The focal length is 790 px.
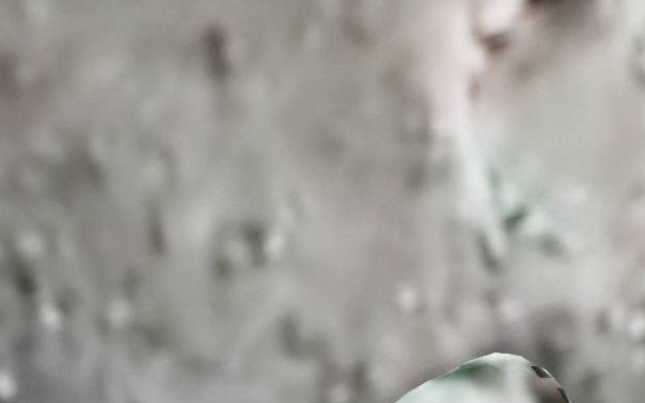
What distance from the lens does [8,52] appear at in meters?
0.107

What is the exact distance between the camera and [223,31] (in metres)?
0.104

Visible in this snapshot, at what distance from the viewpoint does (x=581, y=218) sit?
103 mm

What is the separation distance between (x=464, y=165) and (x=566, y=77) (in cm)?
1.8

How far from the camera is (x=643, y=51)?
102 mm

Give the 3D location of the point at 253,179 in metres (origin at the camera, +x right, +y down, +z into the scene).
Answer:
(-0.009, -0.003, 0.104)

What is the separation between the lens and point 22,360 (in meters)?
0.110

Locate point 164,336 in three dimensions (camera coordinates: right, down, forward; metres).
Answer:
(-0.021, 0.018, 0.106)

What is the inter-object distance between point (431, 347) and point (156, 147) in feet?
0.146

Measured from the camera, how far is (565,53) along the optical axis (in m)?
0.102

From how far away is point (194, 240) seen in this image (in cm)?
10.5

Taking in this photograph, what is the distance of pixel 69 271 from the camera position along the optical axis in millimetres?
107

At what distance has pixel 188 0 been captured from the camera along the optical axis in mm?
104

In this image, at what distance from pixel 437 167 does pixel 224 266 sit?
0.031m

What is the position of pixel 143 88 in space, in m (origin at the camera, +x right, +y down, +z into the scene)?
(-0.023, -0.014, 0.105)

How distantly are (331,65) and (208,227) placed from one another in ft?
0.087
